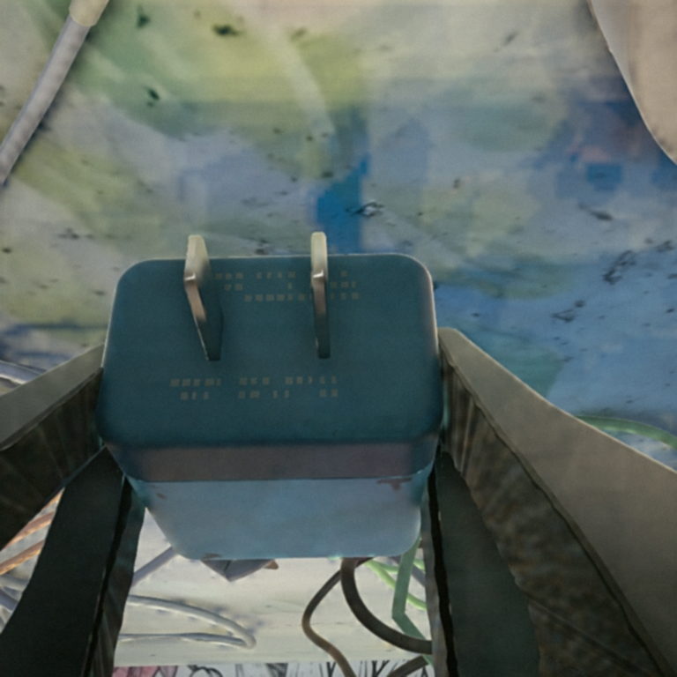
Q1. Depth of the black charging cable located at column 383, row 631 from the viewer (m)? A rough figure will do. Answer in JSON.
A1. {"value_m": 0.17}

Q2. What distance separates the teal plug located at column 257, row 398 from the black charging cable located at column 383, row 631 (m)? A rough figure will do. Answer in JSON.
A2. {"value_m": 0.10}

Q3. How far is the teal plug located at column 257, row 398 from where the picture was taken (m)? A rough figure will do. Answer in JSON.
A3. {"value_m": 0.09}

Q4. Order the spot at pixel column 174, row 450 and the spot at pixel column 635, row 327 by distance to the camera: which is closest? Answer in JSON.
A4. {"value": "spot at pixel column 174, row 450"}

